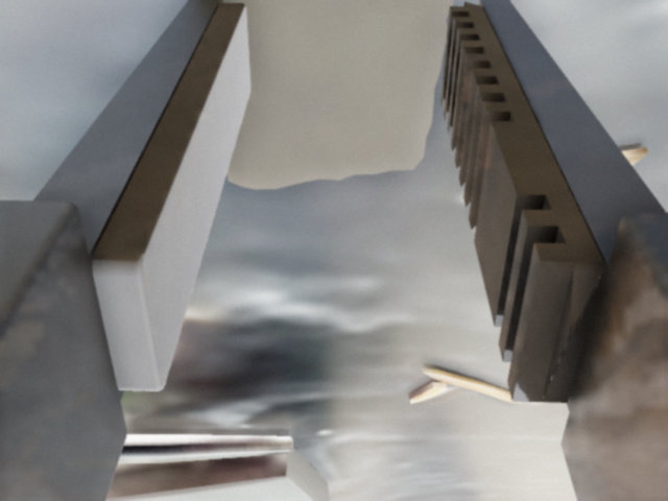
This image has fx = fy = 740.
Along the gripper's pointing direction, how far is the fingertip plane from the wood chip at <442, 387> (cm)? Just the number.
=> 7.7
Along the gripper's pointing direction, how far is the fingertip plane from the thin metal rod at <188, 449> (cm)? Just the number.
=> 7.0
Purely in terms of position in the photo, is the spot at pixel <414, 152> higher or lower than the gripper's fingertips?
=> lower
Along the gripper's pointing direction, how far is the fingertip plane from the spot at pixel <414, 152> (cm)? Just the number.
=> 3.0
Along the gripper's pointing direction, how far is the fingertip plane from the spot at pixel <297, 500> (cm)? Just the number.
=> 8.5
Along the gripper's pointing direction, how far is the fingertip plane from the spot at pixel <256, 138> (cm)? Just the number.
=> 2.2
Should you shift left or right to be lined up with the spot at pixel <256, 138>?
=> left
